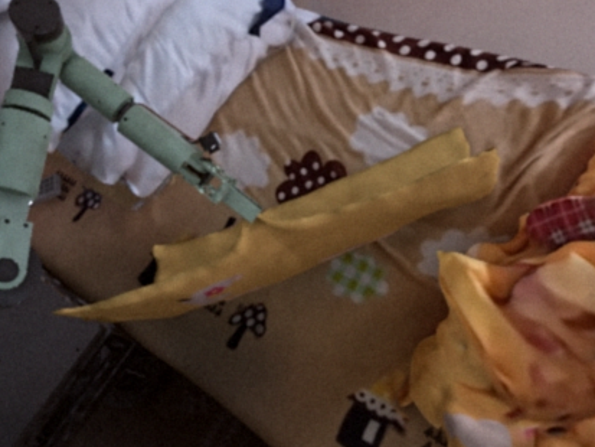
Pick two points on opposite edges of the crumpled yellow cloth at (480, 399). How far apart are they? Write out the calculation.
Physical span ~ 21.8 cm
Opposite edges: (406, 381), (548, 416)
Apparent span = sqrt((548 - 406)**2 + (416 - 381)**2) = 146 px
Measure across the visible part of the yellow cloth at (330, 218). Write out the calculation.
Physical span ~ 65.4 cm
Opposite edges: (80, 317), (496, 153)
Apparent span = sqrt((496 - 80)**2 + (317 - 153)**2) = 447 px
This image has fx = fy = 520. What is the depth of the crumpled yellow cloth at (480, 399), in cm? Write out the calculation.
Distance = focal length * physical span / apparent span = 520 * 21.8 / 146 = 77.6 cm
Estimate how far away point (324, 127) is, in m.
1.197
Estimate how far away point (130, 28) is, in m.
1.055
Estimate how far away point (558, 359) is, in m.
0.754
